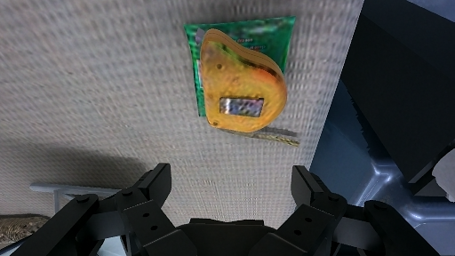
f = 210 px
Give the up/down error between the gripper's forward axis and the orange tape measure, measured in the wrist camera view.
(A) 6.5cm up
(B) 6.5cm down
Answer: A
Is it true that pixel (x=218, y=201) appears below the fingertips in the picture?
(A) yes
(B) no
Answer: A
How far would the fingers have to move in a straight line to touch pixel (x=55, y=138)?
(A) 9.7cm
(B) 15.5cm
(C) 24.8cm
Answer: C
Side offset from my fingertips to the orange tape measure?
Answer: 1.6cm right
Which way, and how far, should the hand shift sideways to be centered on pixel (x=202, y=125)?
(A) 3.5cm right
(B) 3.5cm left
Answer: B
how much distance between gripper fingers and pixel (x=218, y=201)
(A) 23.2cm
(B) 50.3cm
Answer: A
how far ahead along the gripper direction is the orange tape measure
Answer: 1.5cm
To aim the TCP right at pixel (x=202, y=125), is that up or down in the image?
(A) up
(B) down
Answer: A
